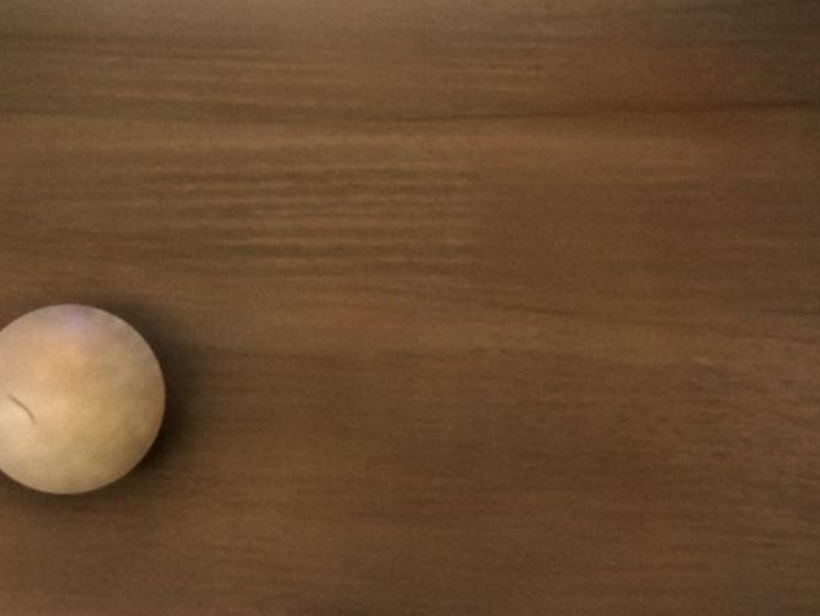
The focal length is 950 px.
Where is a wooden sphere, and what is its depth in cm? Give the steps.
Location: (78, 384)
Edges: (67, 304), (67, 493)
Span in pixels = 493 − 304 = 189 px
True span ≈ 4.0 cm
Depth = focal length × true span / span in pixels = 950 × 4.0 / 189 = 20.1 cm
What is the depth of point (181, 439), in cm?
22.8
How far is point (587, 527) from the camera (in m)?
0.220
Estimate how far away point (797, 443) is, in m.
0.223
